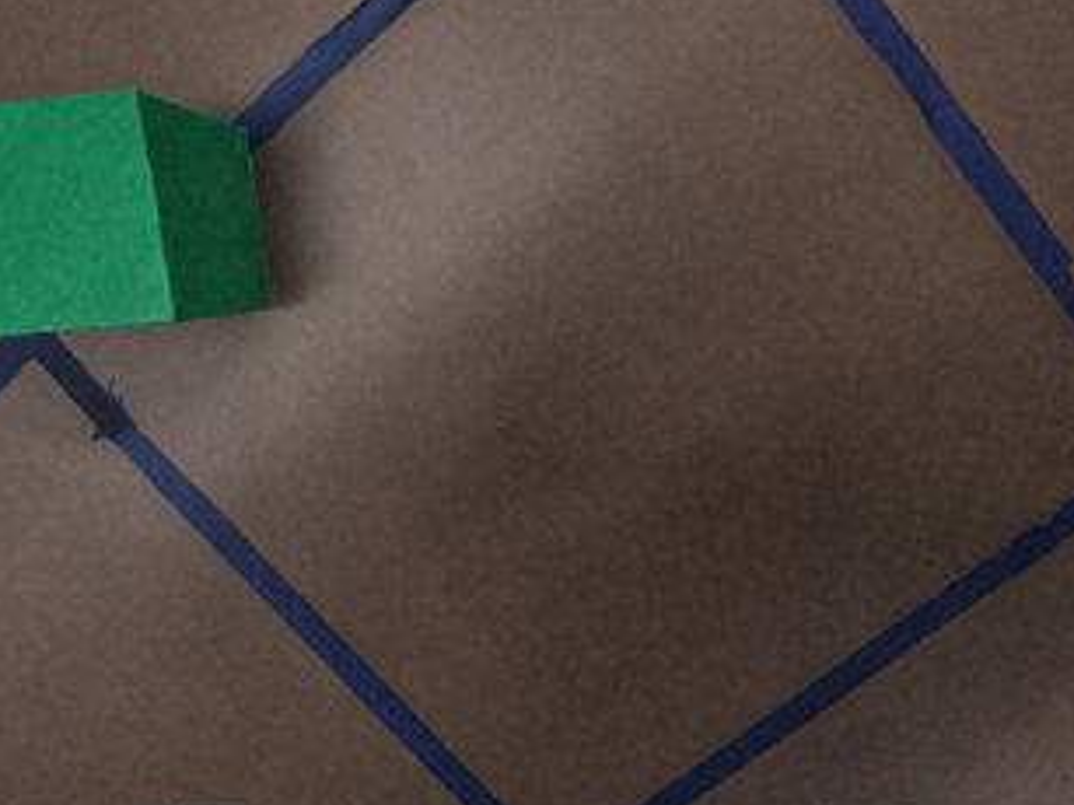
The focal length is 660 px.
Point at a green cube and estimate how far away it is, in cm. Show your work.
Location: (82, 190)
Edge pixels: (80, 94), (102, 328)
Apparent size = √((102 − 80)² + (328 − 94)²) = 235 px
Real size ≈ 4.8 cm
Distance = focal length × real size / apparent size = 660 × 4.8 / 235 = 13.5 cm
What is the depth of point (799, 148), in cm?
18.3
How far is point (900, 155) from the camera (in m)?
0.182
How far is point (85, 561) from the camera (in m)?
0.205
